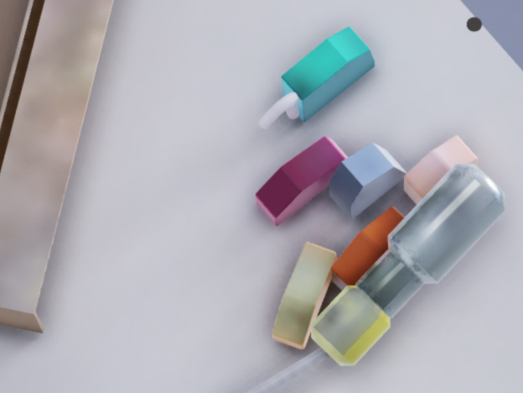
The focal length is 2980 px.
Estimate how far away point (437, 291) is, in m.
0.977
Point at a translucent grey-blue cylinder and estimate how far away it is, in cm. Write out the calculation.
Position in the image: (410, 254)
Edge pixels: (344, 288), (387, 329)
Apparent size = sqrt((387 - 344)^2 + (329 - 288)^2) = 59 px
Real size: about 1.9 cm
Distance from the camera = focal length * real size / apparent size = 2980 * 1.9 / 59 = 96.0 cm
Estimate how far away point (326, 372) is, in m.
0.970
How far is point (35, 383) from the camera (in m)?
0.973
